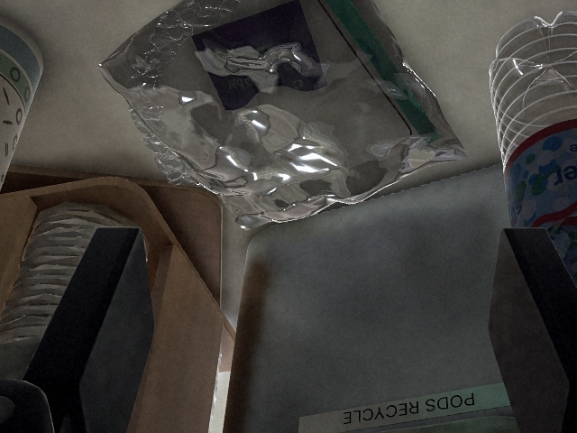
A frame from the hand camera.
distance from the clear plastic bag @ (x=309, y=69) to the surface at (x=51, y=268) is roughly 7 in
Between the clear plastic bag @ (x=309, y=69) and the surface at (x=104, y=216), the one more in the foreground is the clear plastic bag @ (x=309, y=69).
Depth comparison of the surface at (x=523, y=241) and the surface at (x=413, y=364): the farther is the surface at (x=413, y=364).
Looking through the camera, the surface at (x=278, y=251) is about 20 in away.
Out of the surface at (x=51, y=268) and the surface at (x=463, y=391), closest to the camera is the surface at (x=463, y=391).
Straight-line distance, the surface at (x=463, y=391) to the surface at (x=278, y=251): 7 in.
